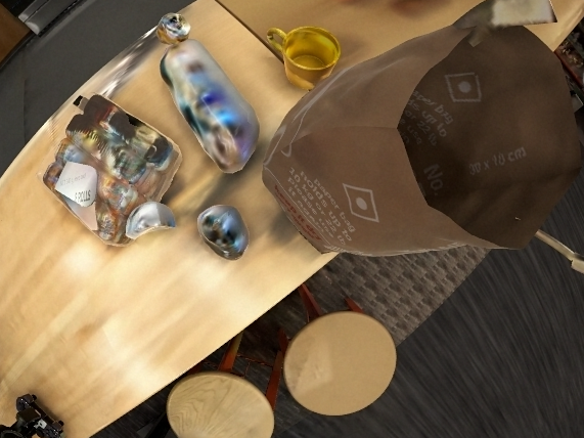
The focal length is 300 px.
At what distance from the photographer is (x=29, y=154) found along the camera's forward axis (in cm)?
47.7

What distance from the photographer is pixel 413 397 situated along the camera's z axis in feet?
4.630

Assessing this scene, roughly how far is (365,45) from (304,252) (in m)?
0.422

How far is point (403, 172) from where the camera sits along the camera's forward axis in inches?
6.71

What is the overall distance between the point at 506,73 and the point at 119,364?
2.328ft

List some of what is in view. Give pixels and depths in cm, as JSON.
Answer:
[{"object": "stool", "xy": [330, 371], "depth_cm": 77.5}, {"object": "packaged bread bag", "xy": [98, 161], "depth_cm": 39.3}, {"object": "large brown bag", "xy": [380, 151], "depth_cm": 18.0}, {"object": "yellow container", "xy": [315, 59], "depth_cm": 50.9}, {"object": "shiny elongated package", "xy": [190, 82], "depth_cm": 41.9}]

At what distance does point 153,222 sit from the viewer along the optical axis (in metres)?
0.411

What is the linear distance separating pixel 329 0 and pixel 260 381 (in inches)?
61.83

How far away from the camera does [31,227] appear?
46.5 cm

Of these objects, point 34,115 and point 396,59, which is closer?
point 396,59

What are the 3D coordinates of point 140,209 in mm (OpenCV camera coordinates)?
(-229, -16, 421)

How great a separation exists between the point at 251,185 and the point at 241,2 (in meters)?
0.405

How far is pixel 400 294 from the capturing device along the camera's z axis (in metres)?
1.461

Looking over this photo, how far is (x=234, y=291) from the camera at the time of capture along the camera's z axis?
480 millimetres

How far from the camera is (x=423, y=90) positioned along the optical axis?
30.5 cm

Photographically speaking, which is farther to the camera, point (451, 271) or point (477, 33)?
point (451, 271)

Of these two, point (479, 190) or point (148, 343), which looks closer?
point (479, 190)

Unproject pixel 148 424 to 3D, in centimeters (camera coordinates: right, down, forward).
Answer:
(-75.2, 107.2, 121.0)
